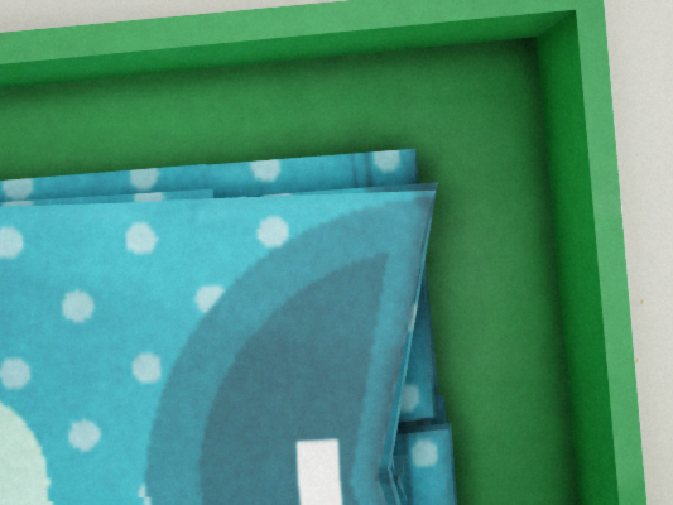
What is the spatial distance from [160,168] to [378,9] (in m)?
0.08

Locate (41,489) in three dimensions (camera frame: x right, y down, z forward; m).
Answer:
(-0.082, 0.066, 0.228)

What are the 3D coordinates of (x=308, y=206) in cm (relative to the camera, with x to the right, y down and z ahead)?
(-0.8, -1.3, 22.9)

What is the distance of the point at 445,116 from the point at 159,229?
0.09 metres

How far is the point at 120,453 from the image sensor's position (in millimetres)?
229

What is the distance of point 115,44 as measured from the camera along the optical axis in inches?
8.25

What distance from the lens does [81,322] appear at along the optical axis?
226mm

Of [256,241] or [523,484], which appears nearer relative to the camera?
[256,241]

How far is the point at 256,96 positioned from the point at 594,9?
0.324 ft

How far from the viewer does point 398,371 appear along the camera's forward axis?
23.4cm

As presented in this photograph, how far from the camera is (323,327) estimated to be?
230 millimetres

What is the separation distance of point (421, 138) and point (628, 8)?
7.8cm

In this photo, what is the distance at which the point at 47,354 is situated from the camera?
0.23m

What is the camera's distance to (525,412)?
0.26m

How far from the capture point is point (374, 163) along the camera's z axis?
24.2cm

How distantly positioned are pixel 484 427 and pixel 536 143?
0.09 metres

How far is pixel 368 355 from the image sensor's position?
0.758 feet

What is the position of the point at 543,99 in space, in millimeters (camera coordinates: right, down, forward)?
(64, -47, 250)

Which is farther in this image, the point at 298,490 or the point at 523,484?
the point at 523,484
